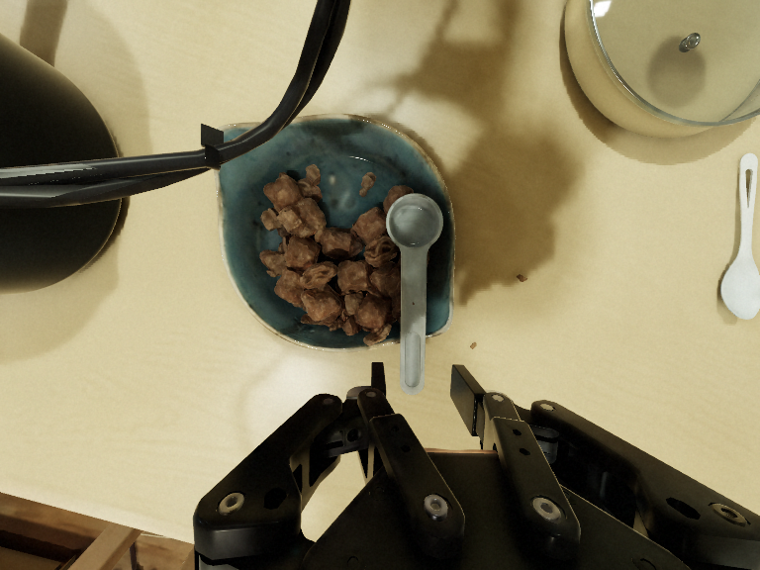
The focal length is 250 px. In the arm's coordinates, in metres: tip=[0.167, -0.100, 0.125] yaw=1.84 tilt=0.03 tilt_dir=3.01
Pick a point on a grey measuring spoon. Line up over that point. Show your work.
Grey measuring spoon: pixel (411, 230)
Where the gripper would land: (408, 358)
Error right in the picture ≈ -0.001 m
Error up in the picture ≈ 0.098 m
Picture right, in the arm's axes = (cos(yaw), sin(yaw)) = (cos(1.84), sin(1.84)) = (-0.266, 0.964)
Picture up, in the arm's axes = (-sin(yaw), cos(yaw)) = (-0.964, -0.266)
Move = error right * picture right + error up * picture up = -0.001 * (-0.266, 0.964) + 0.098 * (-0.964, -0.266) = (-0.094, -0.027) m
Target = tip + move = (0.167, -0.100) + (-0.094, -0.027) = (0.073, -0.127) m
Distance to move = sqrt((-0.094)^2 + (-0.027)^2) = 0.098 m
Lined up before moving (within 0.02 m)? 0.098 >= 0.02, so no
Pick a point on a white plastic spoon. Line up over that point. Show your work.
White plastic spoon: pixel (743, 295)
Where the gripper would land: (408, 358)
Error right in the picture ≈ 0.325 m
Error up in the picture ≈ 0.057 m
Picture right, in the arm's axes = (cos(yaw), sin(yaw)) = (cos(1.84), sin(1.84)) = (-0.266, 0.964)
Picture up, in the arm's axes = (-sin(yaw), cos(yaw)) = (-0.964, -0.266)
Move = error right * picture right + error up * picture up = 0.325 * (-0.266, 0.964) + 0.057 * (-0.964, -0.266) = (-0.141, 0.298) m
Target = tip + move = (0.167, -0.100) + (-0.141, 0.298) = (0.026, 0.198) m
Distance to move = sqrt((-0.141)^2 + 0.298^2) = 0.330 m
Lined up before moving (within 0.02 m)? 0.330 >= 0.02, so no
